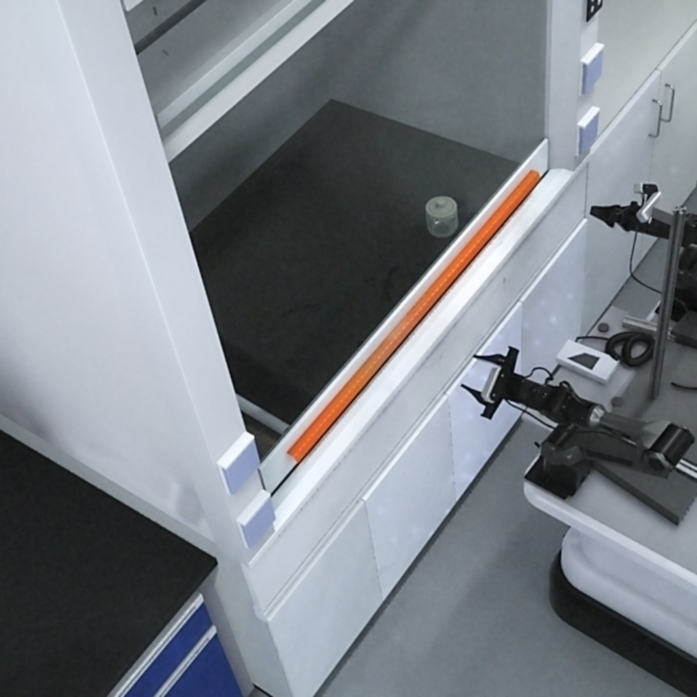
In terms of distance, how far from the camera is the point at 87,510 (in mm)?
2622

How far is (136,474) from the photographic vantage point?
2431 mm

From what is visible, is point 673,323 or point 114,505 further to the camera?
point 673,323

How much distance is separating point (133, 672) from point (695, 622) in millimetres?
1331

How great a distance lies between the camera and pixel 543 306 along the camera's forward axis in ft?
10.756

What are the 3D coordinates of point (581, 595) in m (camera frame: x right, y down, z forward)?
(0.601, 0.638, 2.960)

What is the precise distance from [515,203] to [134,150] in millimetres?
1488

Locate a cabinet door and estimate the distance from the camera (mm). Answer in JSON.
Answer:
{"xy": [552, 288], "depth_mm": 3283}

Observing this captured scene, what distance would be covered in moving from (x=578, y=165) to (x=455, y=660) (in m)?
1.379

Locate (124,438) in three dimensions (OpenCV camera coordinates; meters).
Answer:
(-0.453, 0.183, 2.323)

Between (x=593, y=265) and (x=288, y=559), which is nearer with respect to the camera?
(x=288, y=559)

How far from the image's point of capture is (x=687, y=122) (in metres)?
3.785

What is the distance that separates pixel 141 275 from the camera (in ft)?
5.805

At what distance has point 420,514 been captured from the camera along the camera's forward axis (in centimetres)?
310.8

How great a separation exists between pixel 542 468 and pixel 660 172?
157.0 centimetres

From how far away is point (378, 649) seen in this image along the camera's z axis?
3.155 m

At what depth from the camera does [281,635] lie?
2.655 metres

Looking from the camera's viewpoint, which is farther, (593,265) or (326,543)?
(593,265)
